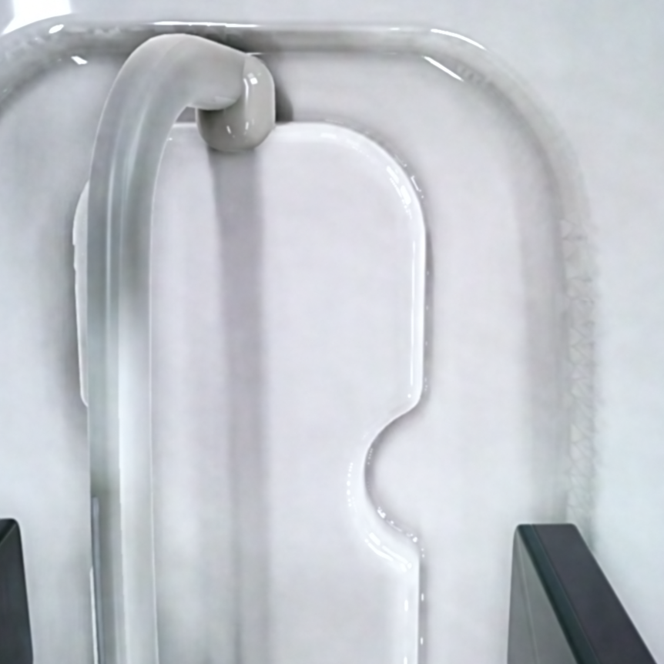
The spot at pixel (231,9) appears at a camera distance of 0.113 metres.
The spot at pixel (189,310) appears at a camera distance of 0.120 metres.
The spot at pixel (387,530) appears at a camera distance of 0.132 metres.
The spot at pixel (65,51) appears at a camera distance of 0.119 metres.
